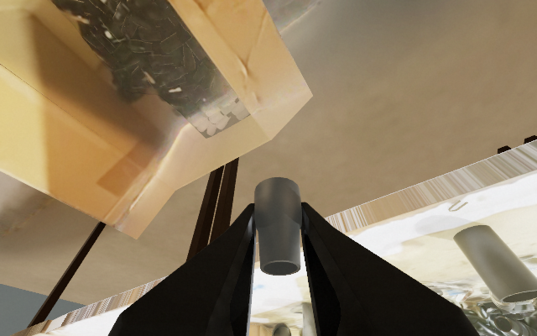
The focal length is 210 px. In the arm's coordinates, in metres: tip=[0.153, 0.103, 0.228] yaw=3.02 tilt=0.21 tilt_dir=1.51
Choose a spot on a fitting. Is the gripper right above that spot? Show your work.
Fitting: pixel (488, 244)
Where the gripper would land: (269, 64)
Gap right in the picture ~ 0.137 m
Gap up in the picture ~ -0.039 m
Picture right, in the arm's axes = (cos(yaw), sin(yaw)) = (cos(3.02), sin(3.02)) = (-0.993, 0.121)
Picture up, in the arm's axes = (-sin(yaw), cos(yaw)) = (-0.121, -0.993)
Move = gap right * picture right + gap up * picture up = 0.137 * (-0.993, 0.121) + (-0.039) * (-0.121, -0.993) = (-0.131, 0.055) m
New position = tip + move = (0.153, 0.103) + (-0.131, 0.055) = (0.022, 0.158) m
Distance to move = sqrt((-0.131)**2 + 0.055**2) = 0.142 m
Lined up (within 0.02 m)? 0.142 >= 0.02, so no
